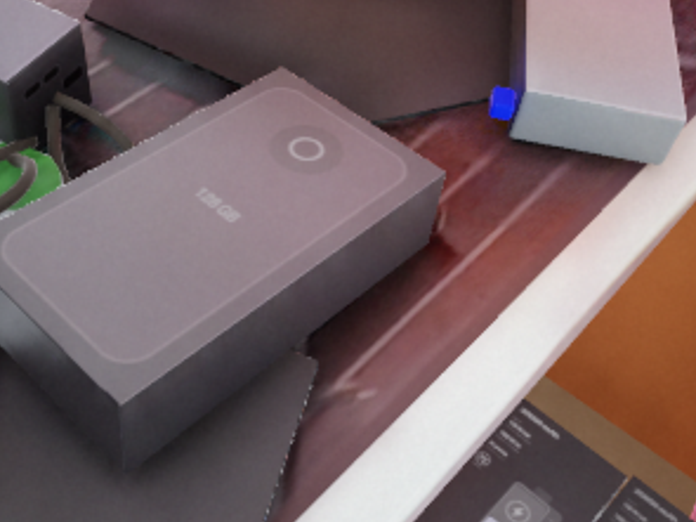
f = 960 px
- whether the surface at (104,315) is farther from the viewer than the surface at (5,185)
= no
- Checking: how far is the grey rectangular box at (569,67) from my camera right now (cm)? Digits only.
= 44.9
- is the surface at (185,400) closer than 15 cm to the camera
= no
- Which sits in front relative to the camera, the surface at (369,168) or the surface at (373,107)?
= surface at (369,168)
- Where along the depth axis is the surface at (95,433), counting from the camera (cm)? Digits only.
= 32.1
- Depth of the surface at (260,490) from the viewer (cm)? Digits only.
= 33.2
